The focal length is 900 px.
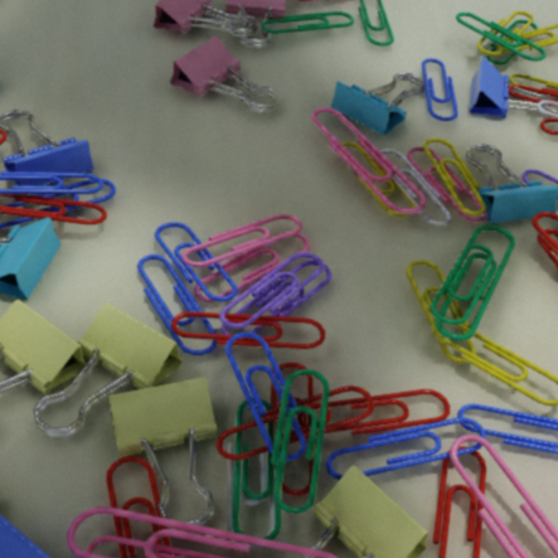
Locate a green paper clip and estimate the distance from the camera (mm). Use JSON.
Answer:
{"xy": [323, 408], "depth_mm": 172}

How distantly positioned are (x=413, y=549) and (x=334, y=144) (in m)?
0.122

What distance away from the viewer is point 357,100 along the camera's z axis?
26.1 centimetres

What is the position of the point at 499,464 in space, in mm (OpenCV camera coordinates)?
(43, 36, 171)

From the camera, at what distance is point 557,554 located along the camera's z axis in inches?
6.27

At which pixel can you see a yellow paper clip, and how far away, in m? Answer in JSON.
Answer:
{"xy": [467, 358], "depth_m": 0.193}

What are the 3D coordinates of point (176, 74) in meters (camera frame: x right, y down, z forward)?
(-0.029, -0.059, 0.270)

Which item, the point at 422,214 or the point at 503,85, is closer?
the point at 422,214

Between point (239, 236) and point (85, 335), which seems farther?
point (239, 236)

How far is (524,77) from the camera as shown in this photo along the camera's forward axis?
28.5cm

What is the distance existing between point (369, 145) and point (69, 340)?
104 millimetres

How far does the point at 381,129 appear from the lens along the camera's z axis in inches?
10.18

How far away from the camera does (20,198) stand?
8.71 inches

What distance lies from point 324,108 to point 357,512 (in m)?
0.133

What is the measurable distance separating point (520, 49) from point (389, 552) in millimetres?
192

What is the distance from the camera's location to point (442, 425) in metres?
0.180

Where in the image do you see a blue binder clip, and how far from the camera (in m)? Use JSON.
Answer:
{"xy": [494, 82], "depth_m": 0.274}

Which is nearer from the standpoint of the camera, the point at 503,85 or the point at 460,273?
the point at 460,273

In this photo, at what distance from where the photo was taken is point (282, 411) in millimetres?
171

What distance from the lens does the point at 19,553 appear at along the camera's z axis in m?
0.152

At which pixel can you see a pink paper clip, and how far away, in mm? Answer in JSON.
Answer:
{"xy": [367, 148], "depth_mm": 247}
